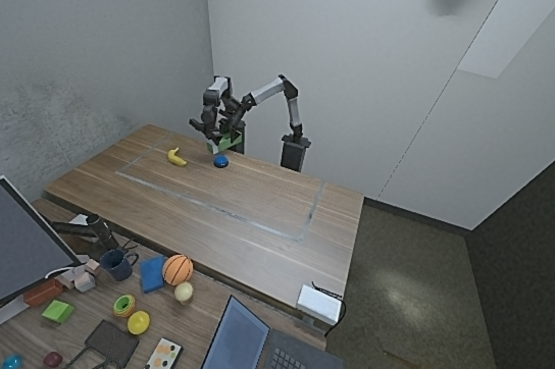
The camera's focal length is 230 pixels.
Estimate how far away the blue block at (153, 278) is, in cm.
94.2
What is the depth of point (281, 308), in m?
1.670
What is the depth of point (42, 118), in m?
1.088
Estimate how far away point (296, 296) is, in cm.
86.5
